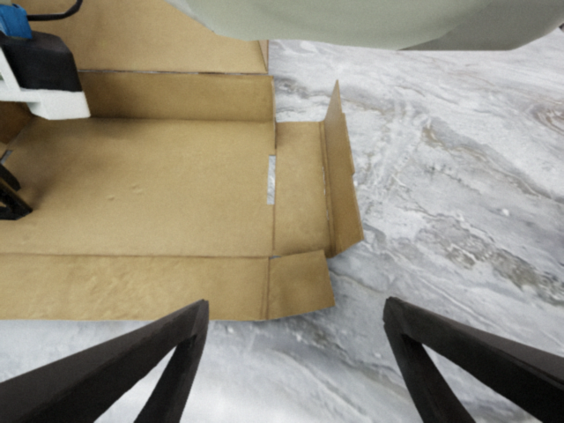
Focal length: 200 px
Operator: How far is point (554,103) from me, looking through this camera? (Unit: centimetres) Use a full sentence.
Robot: From the viewpoint of this photo, point (554,103) is 25.4 centimetres away.
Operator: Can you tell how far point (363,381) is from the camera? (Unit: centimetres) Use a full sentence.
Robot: The depth at point (363,381) is 13.2 centimetres.
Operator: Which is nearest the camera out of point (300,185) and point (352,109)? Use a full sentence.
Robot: In the comparison between point (300,185) and point (352,109), the closer to the camera is point (300,185).
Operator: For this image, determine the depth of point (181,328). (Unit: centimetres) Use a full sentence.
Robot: Point (181,328) is at a depth of 6.4 centimetres.
